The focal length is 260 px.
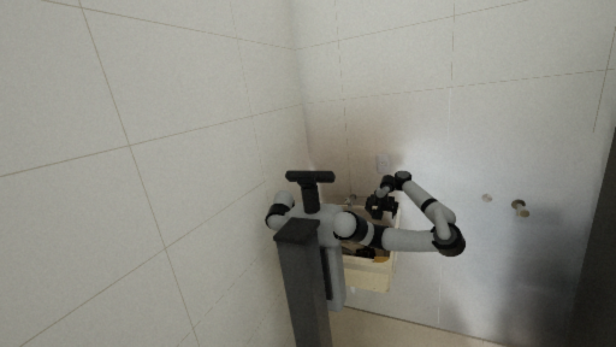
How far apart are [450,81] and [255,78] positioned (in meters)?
0.924

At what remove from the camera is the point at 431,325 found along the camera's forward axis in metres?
1.735

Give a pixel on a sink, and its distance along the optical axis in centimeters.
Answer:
[375,272], 112.9 centimeters

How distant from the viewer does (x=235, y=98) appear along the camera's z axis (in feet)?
3.326

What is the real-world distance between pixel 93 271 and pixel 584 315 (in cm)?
190.0

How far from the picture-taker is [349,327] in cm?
182.7

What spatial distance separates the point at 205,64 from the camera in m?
0.872

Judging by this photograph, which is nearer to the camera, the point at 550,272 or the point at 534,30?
the point at 534,30

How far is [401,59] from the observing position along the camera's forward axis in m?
1.287

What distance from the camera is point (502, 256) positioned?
1403 mm

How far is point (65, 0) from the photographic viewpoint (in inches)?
20.88

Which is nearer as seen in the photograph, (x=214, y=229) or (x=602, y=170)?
(x=214, y=229)

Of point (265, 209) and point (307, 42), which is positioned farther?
point (307, 42)

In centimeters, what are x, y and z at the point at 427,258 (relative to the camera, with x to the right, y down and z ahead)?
(74.0, 52.4, 158.3)

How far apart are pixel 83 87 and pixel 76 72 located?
3.0 cm

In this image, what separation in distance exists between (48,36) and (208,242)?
66.2cm

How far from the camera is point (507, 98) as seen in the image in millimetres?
1168

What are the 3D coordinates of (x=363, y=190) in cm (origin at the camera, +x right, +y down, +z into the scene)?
(35.1, 10.9, 160.5)
